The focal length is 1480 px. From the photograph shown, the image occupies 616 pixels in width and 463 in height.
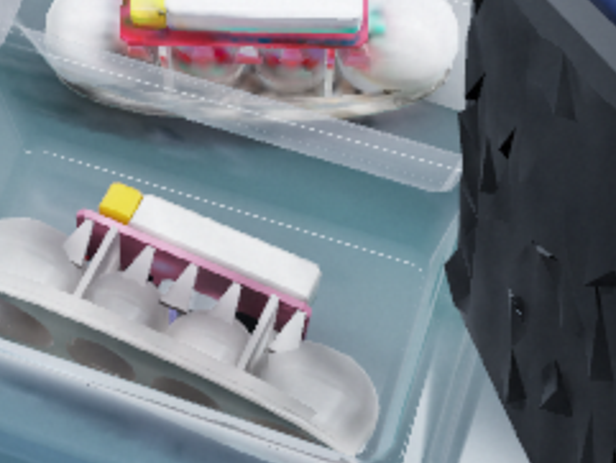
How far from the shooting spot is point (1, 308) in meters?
0.202

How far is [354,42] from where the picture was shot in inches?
8.01

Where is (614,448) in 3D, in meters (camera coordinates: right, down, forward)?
(0.014, 0.010, 0.068)

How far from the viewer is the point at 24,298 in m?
0.187

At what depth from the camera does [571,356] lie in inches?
2.91

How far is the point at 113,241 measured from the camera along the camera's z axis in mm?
196

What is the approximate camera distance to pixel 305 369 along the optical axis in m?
0.189

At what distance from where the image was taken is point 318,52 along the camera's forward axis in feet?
0.689

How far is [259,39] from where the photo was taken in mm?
203

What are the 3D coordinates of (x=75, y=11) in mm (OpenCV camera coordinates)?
(-33, -31, 208)

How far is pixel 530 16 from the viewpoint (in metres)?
0.077

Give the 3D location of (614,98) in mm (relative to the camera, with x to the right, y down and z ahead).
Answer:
(13, -6, 65)
